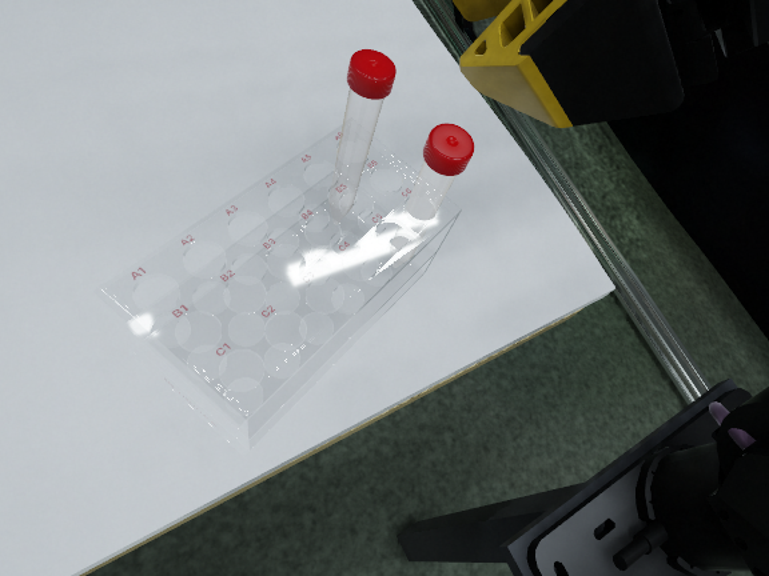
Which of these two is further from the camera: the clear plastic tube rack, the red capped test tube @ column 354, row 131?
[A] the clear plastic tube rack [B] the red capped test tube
[B] the red capped test tube
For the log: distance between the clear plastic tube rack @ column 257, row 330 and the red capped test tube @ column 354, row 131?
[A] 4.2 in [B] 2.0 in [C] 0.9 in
[A] 4.2 in
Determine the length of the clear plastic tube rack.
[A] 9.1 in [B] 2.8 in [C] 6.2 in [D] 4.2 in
[C] 6.2 in
